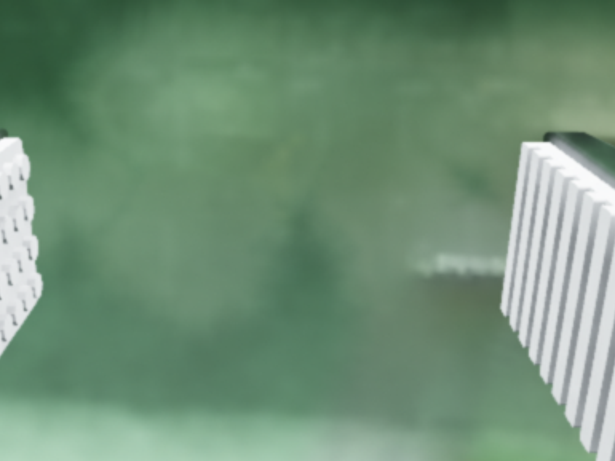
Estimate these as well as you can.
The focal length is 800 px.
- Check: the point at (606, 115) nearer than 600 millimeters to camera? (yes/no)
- No.
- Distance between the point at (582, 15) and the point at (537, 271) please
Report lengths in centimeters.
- 98.0 centimeters.
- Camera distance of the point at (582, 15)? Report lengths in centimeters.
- 98.8 centimeters.
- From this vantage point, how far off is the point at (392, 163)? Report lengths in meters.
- 0.948 meters.
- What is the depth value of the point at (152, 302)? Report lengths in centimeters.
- 90.9 centimeters.
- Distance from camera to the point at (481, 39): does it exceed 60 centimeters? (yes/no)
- Yes.
